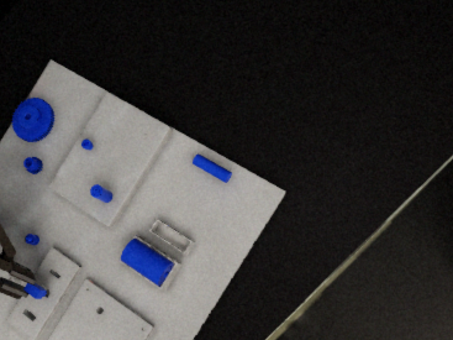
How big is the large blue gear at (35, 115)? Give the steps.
Real span: about 6.2 cm
Opposite edges: (21, 138), (46, 101)
Span in pixels = sqrt((46 - 21)^2 + (138 - 101)^2) = 45 px
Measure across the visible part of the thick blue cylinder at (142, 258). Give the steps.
Real span: about 6.2 cm
Opposite edges: (125, 247), (167, 275)
Span in pixels = sqrt((167 - 125)^2 + (275 - 247)^2) = 50 px
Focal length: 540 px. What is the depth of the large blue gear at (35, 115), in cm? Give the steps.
Depth = focal length * real span / span in pixels = 540 * 6.2 / 45 = 74.4 cm
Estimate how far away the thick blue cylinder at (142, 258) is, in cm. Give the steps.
Depth = focal length * real span / span in pixels = 540 * 6.2 / 50 = 67.0 cm
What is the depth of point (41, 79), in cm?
77.7
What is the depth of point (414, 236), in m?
1.073
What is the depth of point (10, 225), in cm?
75.6
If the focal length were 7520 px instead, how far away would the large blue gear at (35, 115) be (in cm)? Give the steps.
Depth = focal length * real span / span in pixels = 7520 * 6.2 / 45 = 1036.1 cm
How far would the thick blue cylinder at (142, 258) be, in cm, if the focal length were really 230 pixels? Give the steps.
Depth = focal length * real span / span in pixels = 230 * 6.2 / 50 = 28.5 cm
